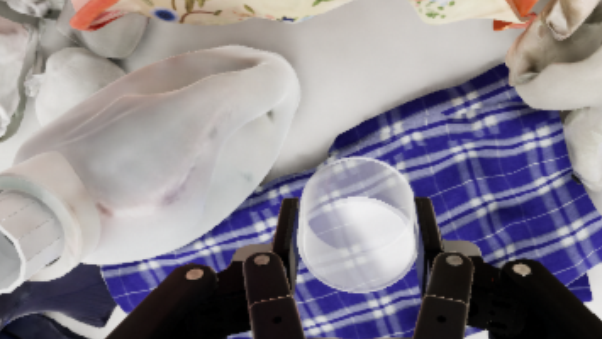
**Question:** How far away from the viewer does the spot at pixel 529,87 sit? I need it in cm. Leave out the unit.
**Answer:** 33.4

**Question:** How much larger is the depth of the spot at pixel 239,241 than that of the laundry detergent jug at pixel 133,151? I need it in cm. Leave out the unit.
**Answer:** 24.4

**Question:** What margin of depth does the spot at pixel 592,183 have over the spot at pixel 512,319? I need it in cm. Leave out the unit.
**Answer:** 27.5

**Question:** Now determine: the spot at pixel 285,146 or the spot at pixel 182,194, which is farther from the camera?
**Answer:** spot at pixel 285,146

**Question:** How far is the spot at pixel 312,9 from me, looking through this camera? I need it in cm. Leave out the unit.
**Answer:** 28.6

